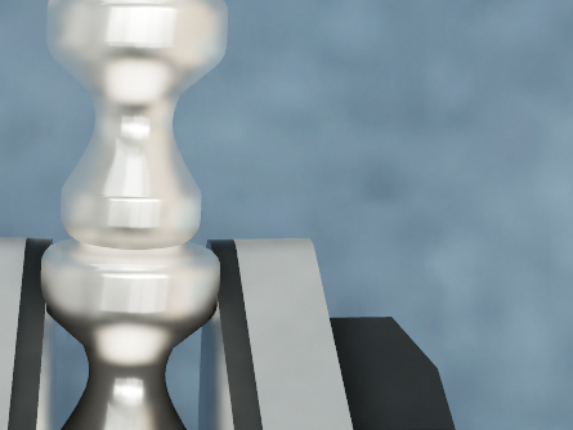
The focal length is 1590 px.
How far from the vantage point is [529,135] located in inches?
7.50

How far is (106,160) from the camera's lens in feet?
0.314

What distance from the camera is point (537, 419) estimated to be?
0.198 metres

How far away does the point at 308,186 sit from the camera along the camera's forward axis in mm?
189

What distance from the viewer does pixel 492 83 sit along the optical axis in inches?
7.43

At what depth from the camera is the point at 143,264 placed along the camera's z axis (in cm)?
9.4

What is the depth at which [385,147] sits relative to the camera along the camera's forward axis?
7.44 inches

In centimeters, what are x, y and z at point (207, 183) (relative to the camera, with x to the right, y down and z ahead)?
(-0.9, -0.4, 18.8)

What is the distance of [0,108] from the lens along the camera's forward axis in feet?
0.601

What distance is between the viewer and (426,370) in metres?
0.101
